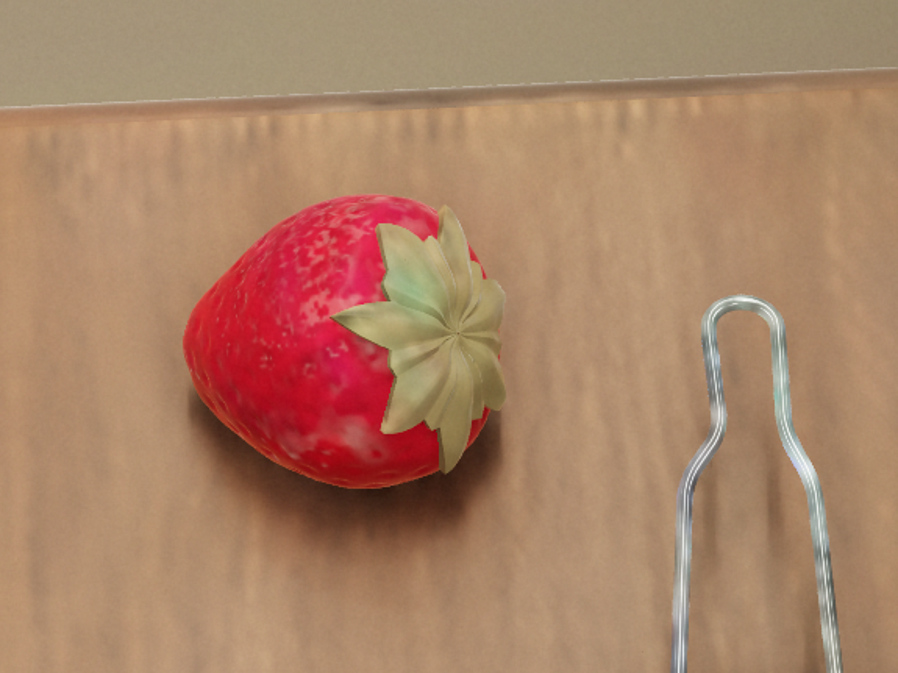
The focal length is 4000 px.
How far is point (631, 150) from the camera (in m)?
0.601
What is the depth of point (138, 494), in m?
0.564
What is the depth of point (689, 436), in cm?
56.6
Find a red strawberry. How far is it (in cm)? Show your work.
Pixel: (306, 344)
Edges: (259, 452), (465, 237)
Apparent span = √((465 - 259)² + (452 - 237)²) = 298 px
Real span ≈ 4.1 cm
Depth = focal length × real span / apparent span = 4000 × 4.1 / 298 = 55.0 cm
